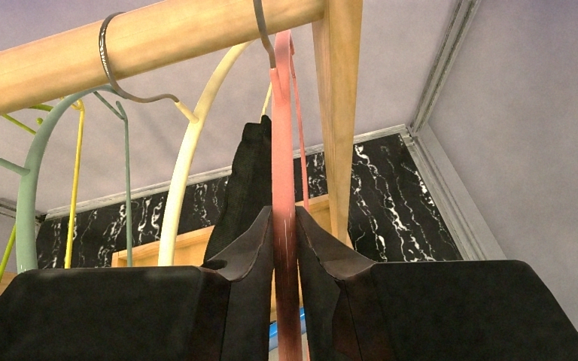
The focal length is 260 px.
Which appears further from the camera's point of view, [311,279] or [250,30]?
[250,30]

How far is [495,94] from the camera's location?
0.50 metres

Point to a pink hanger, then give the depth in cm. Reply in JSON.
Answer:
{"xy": [282, 144], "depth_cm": 14.1}

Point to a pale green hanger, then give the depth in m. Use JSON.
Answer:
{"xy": [28, 228], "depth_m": 0.188}

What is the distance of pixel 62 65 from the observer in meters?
0.13

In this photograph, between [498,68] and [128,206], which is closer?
[128,206]

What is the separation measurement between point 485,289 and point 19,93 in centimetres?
20.4

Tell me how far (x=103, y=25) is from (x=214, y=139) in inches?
23.53

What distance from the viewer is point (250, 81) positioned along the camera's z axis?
57.6 cm

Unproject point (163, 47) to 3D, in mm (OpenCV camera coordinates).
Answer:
(-63, -67, 134)

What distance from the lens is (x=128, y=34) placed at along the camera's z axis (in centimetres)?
12.9

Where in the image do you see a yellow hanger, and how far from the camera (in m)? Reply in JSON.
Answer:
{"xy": [74, 195], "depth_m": 0.326}

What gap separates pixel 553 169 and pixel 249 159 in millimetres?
479

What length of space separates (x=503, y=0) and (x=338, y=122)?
1.536 ft

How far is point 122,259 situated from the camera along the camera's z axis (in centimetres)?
66.1

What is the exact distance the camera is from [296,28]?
0.49 meters

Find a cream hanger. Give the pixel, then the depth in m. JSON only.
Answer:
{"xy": [182, 169], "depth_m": 0.195}

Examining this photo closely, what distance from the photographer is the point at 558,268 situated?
1.482ft

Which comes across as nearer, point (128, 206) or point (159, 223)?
point (128, 206)

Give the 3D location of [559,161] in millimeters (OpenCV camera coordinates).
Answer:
(415, -29, 406)

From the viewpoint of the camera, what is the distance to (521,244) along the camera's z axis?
52.1cm
